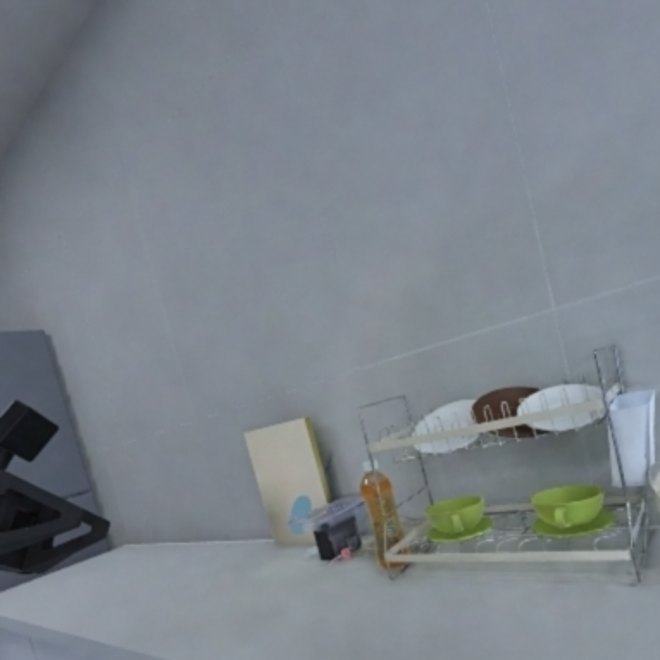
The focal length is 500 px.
**What's the camera depth reading for the cream rectangular board at pixel (281, 476)?
(1) 30.7 inches (2) 18.7 inches (3) 50.4 inches**
3

**camera to the spot at pixel (50, 529) longer than camera to the spot at pixel (564, 533)?
(1) Yes (2) No**
2

**Does the green cup at pixel (572, 505) or the spot at pixel (285, 512) sit farther from the camera?
(1) the green cup at pixel (572, 505) (2) the spot at pixel (285, 512)**
2

**Check which of the spot at pixel (40, 421) and the spot at pixel (302, 476) is farther from the camera.
(1) the spot at pixel (302, 476) (2) the spot at pixel (40, 421)**
1

**between the spot at pixel (7, 421) and the spot at pixel (298, 457) which is further from camera
(1) the spot at pixel (298, 457) (2) the spot at pixel (7, 421)**
1

**How far would I have to move to get from the cream rectangular board at pixel (281, 476) to the green cup at pixel (572, 505) in a straight line?
(1) 30.7 inches (2) 43.0 inches (3) 60.3 inches (4) 21.9 inches**
1

